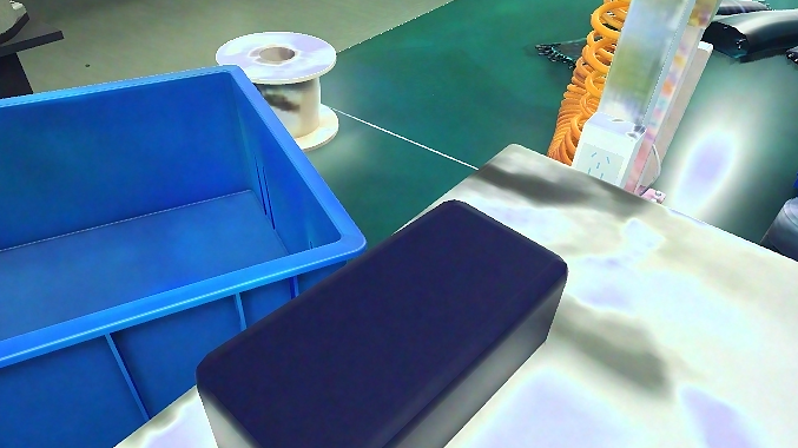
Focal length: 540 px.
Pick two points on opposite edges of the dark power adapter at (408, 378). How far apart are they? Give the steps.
Actual size ≈ 5.1 cm
Endpoints: (314, 284), (460, 430)
Size in pixels = √((460 − 314)² + (430 − 284)²) = 206 px
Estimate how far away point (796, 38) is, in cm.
120.8
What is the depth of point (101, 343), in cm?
34.6
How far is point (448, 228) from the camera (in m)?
0.157
